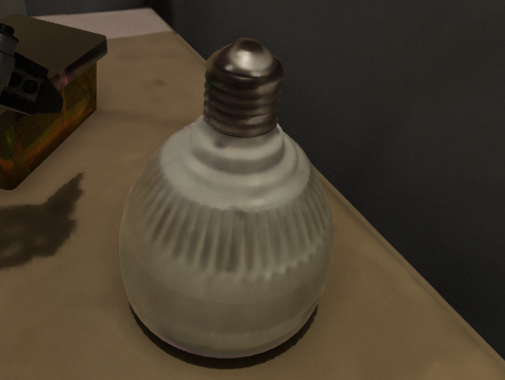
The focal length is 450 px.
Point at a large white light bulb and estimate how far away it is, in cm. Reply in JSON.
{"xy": [206, 276], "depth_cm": 14.6}
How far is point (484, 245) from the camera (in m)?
0.228
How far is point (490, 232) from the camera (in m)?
0.225
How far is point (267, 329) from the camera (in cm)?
16.0
